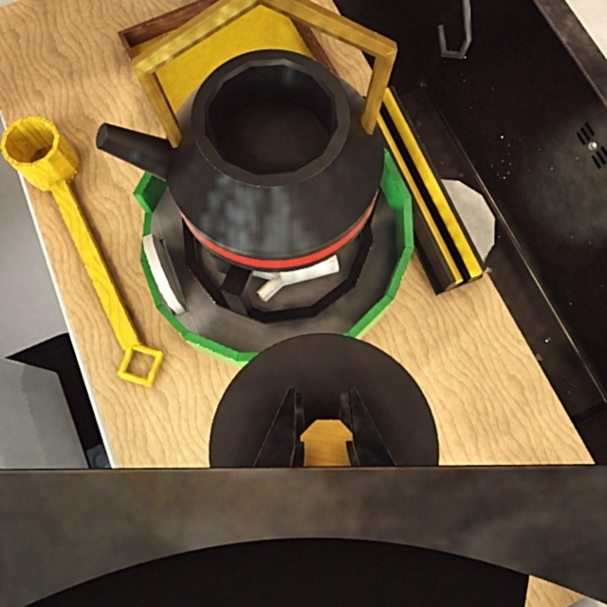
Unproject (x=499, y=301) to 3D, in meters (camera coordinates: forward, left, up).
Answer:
(0.344, -0.134, 0.002)

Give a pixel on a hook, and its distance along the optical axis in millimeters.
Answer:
(449, 53), 458 millimeters

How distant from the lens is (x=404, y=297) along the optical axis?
344mm

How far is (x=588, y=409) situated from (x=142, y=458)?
1.534ft

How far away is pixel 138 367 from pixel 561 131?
0.417 metres

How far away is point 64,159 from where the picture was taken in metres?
0.347

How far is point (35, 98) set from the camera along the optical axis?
0.385 m

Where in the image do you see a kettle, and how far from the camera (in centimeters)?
(311, 172), 19.5 centimeters

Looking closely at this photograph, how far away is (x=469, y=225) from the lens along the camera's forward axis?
522mm

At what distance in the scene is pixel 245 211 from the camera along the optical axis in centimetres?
20.1

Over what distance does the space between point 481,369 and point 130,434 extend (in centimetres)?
23.2

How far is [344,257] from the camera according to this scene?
30.3cm

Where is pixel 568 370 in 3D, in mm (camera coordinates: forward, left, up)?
(553, -292, -74)

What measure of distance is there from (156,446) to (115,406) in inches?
1.48

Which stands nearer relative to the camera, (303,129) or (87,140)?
(303,129)

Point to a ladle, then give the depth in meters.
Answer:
[33, 158], 0.367 meters

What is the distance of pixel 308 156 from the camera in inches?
8.89

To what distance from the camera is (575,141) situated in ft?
1.467

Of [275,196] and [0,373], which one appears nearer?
[275,196]

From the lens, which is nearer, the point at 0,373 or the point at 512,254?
the point at 512,254
